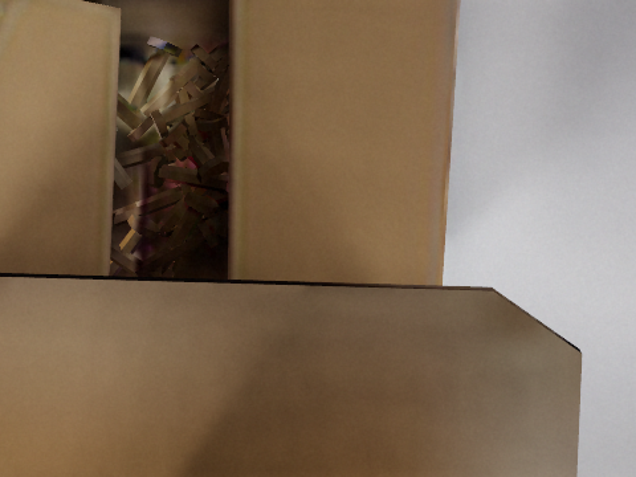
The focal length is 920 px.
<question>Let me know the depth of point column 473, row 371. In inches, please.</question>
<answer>3.1</answer>
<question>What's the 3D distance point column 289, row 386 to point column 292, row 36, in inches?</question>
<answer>2.9</answer>
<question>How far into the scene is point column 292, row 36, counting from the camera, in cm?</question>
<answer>14.0</answer>
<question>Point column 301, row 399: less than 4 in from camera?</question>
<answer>Yes</answer>
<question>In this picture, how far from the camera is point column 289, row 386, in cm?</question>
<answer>8.0</answer>
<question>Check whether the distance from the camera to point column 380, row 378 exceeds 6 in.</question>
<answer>No</answer>
